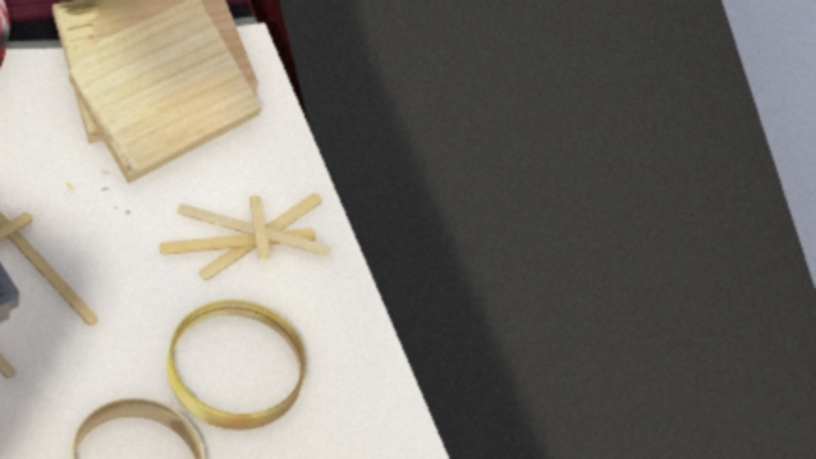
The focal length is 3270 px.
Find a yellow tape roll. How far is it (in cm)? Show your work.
Pixel: (264, 316)
Edges: (167, 364), (306, 364)
Apparent span = 306 − 167 = 139 px
Actual span ≈ 9.7 cm
Depth = focal length × actual span ÷ apparent span = 3270 × 9.7 ÷ 139 = 228.2 cm
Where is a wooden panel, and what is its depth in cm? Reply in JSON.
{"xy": [162, 78], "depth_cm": 236.2}
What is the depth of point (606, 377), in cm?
312.9
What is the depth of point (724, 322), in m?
3.18
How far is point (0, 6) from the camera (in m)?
2.37
